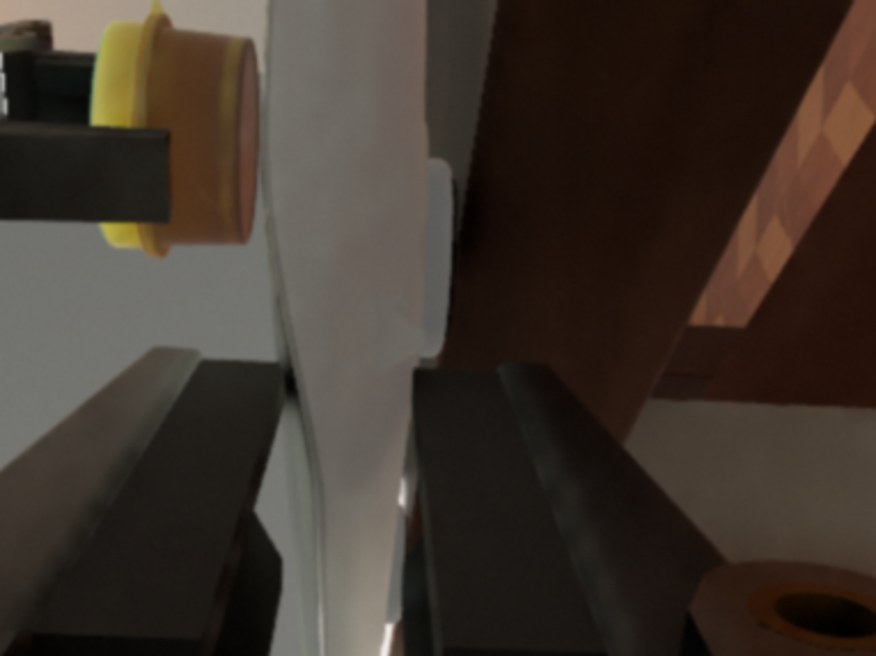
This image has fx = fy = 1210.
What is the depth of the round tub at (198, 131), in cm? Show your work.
Physical span: about 6.0 cm
Endpoints: (198, 32), (198, 245)
Span in the image = 245 - 32 = 213 px
Depth = focal length * physical span / span in the image = 1210 * 6.0 / 213 = 34.1 cm
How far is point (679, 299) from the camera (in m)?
0.132
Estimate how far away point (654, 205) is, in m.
0.117
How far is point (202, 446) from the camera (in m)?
0.082
